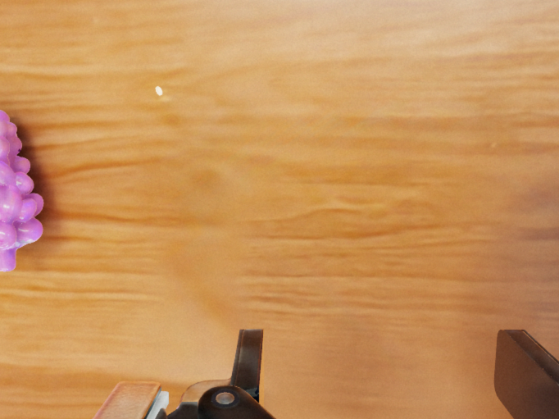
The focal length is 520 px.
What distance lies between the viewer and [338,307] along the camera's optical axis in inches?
10.89

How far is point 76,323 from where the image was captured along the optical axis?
304 mm

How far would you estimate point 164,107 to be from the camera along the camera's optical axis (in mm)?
270

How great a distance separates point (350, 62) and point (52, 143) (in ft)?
0.54

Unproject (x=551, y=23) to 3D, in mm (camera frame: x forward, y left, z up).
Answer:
(235, -120, 82)

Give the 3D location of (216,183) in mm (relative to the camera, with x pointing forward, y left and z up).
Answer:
(274, 33, 14)

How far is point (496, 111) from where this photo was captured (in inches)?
9.67

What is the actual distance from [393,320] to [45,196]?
0.667 feet

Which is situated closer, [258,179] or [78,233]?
[258,179]

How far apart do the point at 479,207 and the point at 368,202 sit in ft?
0.17

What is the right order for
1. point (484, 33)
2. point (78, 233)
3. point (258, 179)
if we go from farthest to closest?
1. point (78, 233)
2. point (258, 179)
3. point (484, 33)

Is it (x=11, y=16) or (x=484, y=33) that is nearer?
(x=484, y=33)

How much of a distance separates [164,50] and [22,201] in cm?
10.6

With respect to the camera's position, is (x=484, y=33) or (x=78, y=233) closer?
(x=484, y=33)

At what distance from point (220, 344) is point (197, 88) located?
0.14 metres

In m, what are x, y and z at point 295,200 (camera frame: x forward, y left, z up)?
(0.269, -0.008, 0.005)

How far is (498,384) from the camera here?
158 mm

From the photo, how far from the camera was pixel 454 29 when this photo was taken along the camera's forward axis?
24.1cm

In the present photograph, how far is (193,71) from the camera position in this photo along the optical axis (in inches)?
10.40

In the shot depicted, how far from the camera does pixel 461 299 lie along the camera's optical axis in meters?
0.27

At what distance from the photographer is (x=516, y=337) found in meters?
0.15

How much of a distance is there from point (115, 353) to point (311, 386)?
11.6 cm

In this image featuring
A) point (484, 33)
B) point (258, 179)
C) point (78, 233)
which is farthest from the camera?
point (78, 233)
